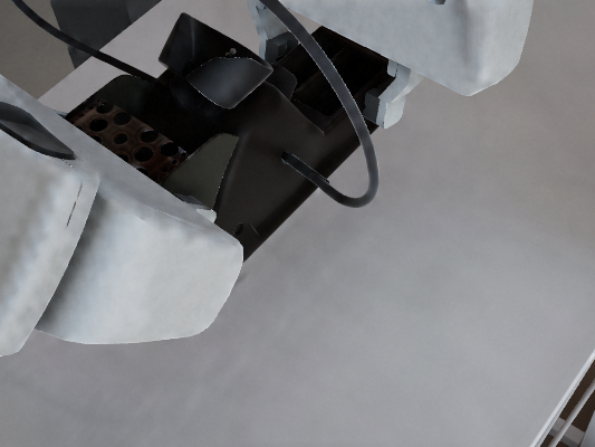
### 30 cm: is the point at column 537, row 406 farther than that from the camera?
yes

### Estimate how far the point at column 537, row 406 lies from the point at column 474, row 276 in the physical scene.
It's about 8.5 cm.

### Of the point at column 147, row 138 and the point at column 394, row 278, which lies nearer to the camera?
The point at column 147, row 138 is closer to the camera.

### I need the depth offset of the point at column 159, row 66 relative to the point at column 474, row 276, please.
Close to 12.6 cm.

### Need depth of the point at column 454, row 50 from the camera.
Maybe 42.4 cm.

